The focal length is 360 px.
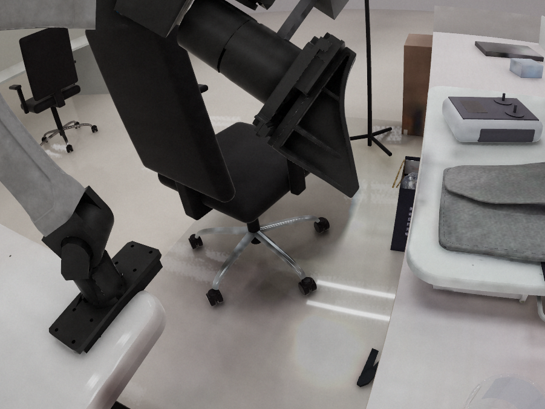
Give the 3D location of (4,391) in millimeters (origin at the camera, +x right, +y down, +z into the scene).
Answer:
(-357, 256, 350)

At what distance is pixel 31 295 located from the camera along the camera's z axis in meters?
0.492

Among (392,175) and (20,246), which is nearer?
(20,246)

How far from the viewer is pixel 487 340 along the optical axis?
1.140 ft

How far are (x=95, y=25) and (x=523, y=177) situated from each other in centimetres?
54.0

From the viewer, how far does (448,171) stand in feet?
1.626

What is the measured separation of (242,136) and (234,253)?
46.5 cm

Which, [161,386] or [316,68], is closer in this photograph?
[316,68]

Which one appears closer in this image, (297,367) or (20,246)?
(20,246)

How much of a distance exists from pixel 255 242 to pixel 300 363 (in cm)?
56.2

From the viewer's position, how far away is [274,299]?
138.2 centimetres

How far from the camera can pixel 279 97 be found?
0.264m

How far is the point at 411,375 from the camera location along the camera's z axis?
33.9cm

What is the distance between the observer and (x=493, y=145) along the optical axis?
0.565m

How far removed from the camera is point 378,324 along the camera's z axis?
3.989 feet

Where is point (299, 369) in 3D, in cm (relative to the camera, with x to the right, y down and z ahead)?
(8.3, 55.1, 112.3)

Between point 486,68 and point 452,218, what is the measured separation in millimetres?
1013
